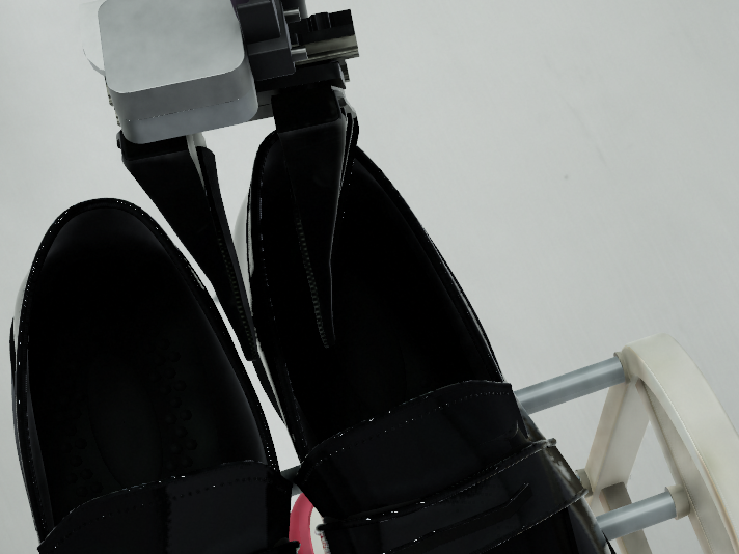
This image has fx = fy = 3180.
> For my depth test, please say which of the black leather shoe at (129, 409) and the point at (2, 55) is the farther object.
the point at (2, 55)
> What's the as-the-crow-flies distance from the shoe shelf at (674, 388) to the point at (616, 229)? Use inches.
approximately 17.9 in
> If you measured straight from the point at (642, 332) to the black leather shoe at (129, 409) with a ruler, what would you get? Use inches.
approximately 18.1 in
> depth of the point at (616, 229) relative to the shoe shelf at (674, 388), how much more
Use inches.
approximately 17.7 in
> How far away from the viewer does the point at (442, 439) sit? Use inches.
approximately 42.2 in
